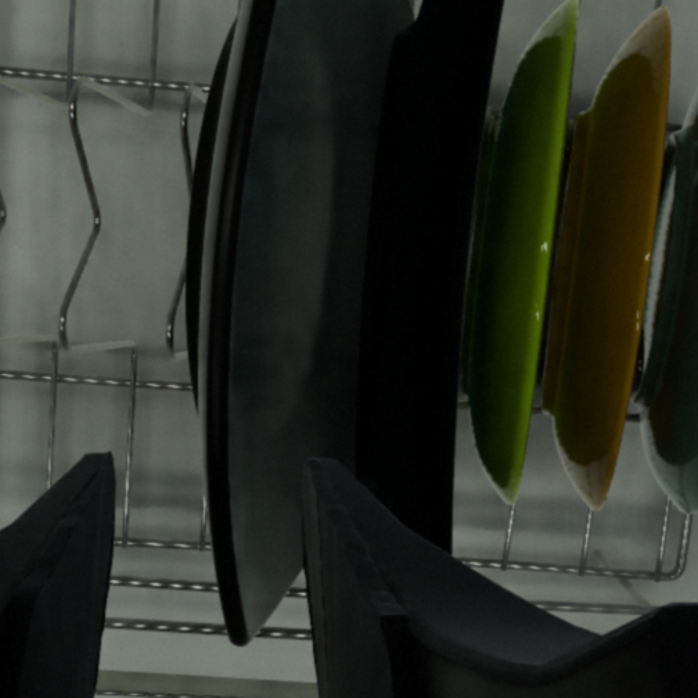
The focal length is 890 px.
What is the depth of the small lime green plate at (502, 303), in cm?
24.3
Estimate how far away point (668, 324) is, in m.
0.25
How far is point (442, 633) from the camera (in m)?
0.07
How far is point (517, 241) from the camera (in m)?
0.21
